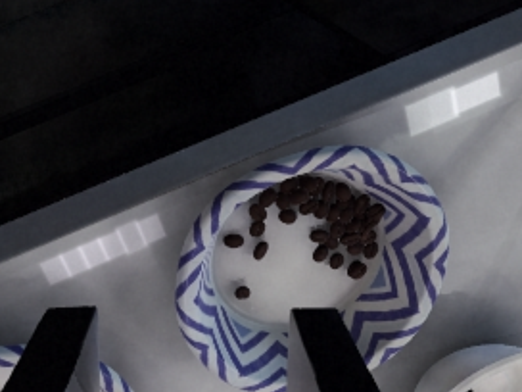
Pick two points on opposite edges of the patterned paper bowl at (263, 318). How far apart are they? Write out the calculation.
True size ≈ 14.9 cm
Opposite edges: (176, 307), (449, 227)
Size in pixels = √((449 − 176)² + (307 − 227)²) = 284 px
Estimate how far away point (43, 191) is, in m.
0.473
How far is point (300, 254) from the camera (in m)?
0.456
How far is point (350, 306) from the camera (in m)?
0.476
